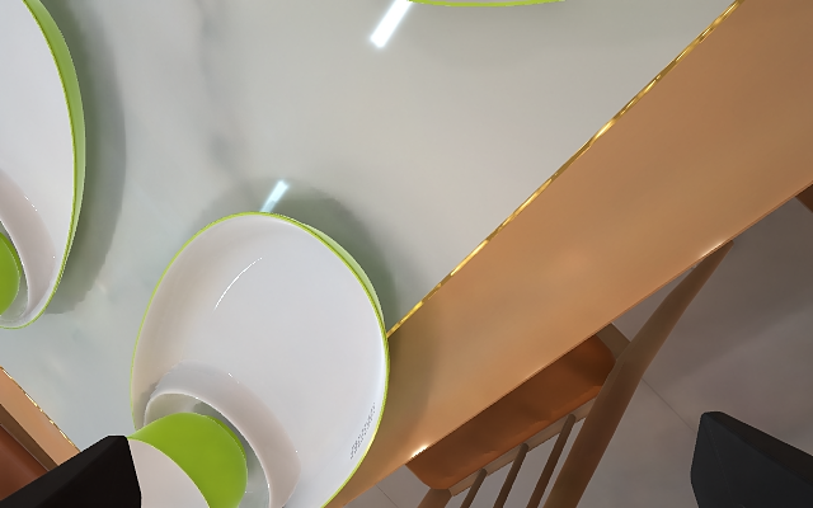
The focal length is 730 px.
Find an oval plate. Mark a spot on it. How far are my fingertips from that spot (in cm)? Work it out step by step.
Where the fingertips would meet: at (416, 454), depth ≈ 11.6 cm
Oval plate: at (302, 320), depth ≈ 50.2 cm
Forward = object depth - fingertip depth = 50.2 - 11.6 = 38.6 cm
Right of the fingertips ≈ -7.3 cm
Down from the fingertips ≈ 1.4 cm
Total distance = √(forward² + right² + down²) = √(38.6² + (-7.3)² + 1.4²) = 39.3 cm
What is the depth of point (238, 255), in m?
0.504
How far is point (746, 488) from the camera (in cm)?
9.9
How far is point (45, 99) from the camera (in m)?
0.539
